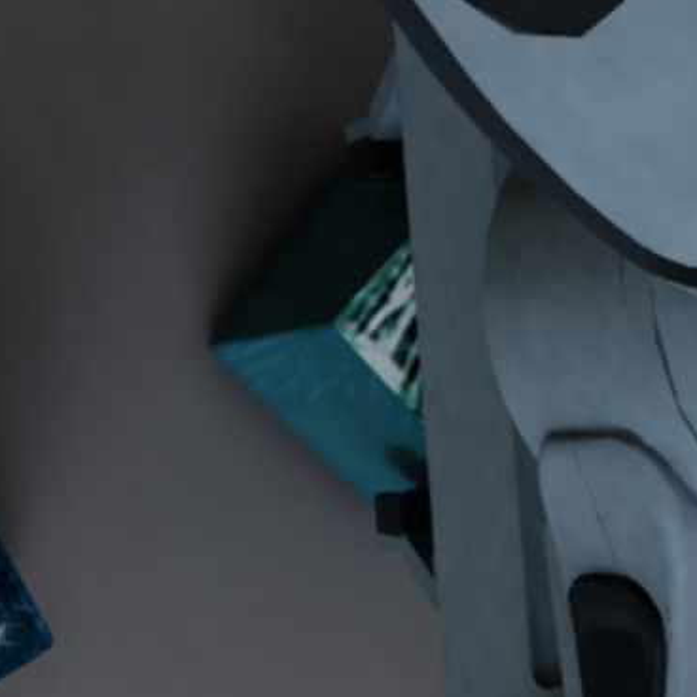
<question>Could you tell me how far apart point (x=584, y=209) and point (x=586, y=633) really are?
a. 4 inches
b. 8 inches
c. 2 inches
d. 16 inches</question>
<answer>a.</answer>
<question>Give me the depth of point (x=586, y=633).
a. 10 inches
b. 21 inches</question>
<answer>a.</answer>
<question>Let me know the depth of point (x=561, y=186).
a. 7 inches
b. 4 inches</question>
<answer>a.</answer>
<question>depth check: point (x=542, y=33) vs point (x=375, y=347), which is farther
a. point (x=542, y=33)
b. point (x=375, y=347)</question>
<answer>b.</answer>
